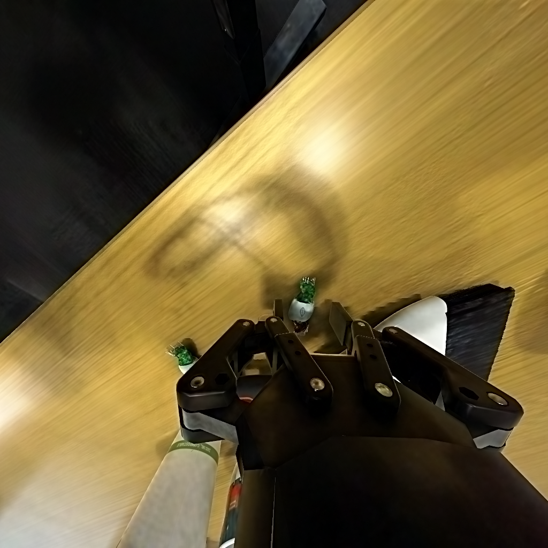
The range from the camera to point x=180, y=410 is 2.9 inches.
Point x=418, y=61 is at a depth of 4.5 inches.
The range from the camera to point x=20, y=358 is 8.3 inches.
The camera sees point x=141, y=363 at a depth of 8.3 inches.
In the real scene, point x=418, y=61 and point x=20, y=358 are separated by 18.7 inches, point to point.
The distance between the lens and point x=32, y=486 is 12.4 inches.
